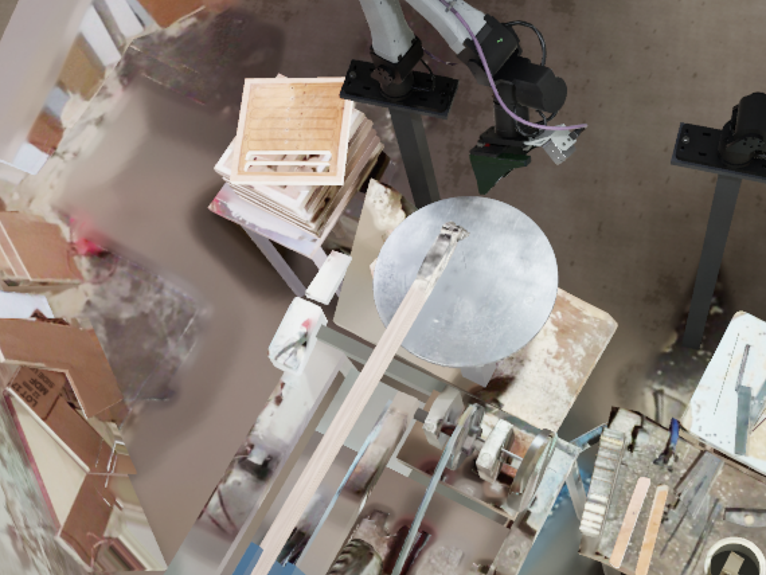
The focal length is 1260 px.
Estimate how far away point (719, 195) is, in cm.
230.7
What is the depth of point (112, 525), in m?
2.993
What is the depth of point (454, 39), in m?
1.943
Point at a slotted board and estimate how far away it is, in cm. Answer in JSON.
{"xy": [261, 122], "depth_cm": 258.9}
